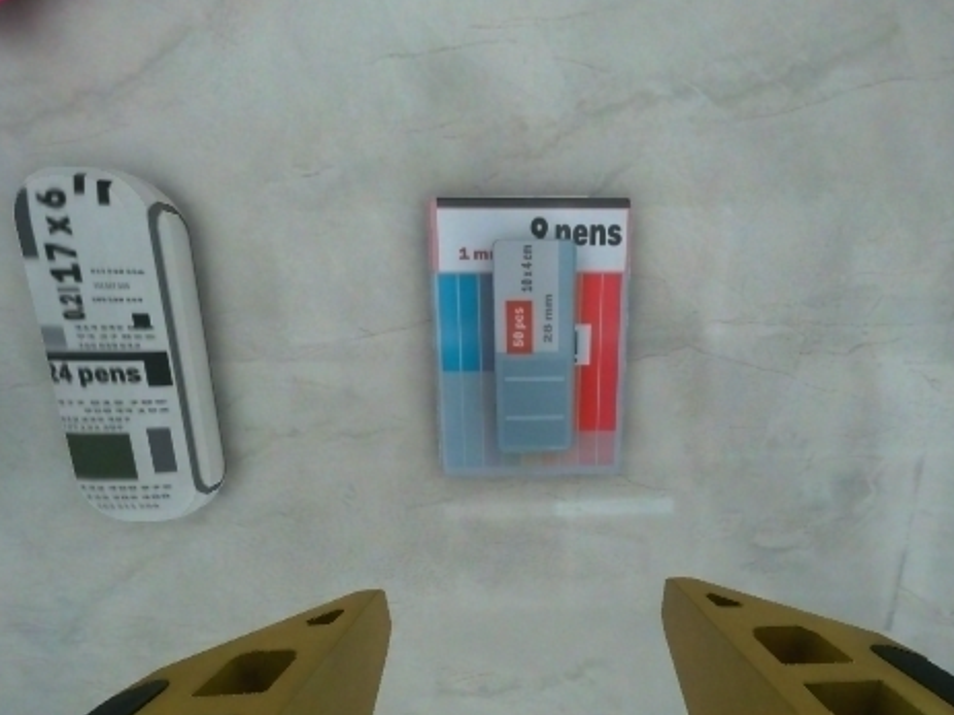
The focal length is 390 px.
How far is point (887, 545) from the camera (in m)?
0.24
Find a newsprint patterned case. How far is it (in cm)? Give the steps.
Position in the image: (128, 256)
Opposite edges: (87, 167), (171, 518)
Apparent size = √((171 - 87)² + (518 - 167)²) = 361 px
Real size ≈ 15.9 cm
Depth = focal length · real size / apparent size = 390 · 15.9 / 361 = 17.2 cm
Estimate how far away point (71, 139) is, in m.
0.18
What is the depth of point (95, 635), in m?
0.23
